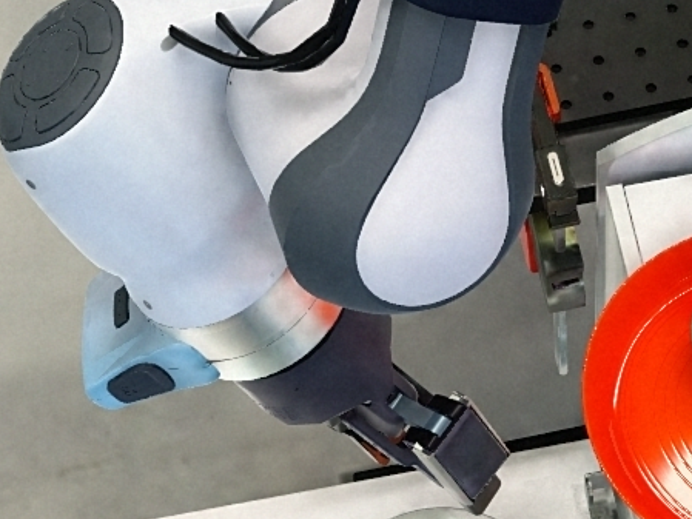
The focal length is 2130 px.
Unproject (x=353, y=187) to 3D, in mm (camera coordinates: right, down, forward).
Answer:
(3, -26, 775)

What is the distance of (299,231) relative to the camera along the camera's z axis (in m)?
0.79

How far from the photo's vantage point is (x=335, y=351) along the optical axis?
3.119 ft

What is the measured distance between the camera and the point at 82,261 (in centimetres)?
203.6

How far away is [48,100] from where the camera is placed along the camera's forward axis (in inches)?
32.60

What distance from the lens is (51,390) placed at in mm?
1979

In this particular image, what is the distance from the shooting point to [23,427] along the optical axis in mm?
1965

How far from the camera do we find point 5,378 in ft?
6.53

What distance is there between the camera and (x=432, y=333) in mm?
1967

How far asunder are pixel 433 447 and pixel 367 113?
0.24 meters

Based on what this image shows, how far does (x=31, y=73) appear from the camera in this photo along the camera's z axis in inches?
33.23

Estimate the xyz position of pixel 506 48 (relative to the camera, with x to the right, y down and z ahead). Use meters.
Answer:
(0.058, -0.076, 0.765)

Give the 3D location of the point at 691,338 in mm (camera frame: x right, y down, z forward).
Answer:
(170, 39, 1045)
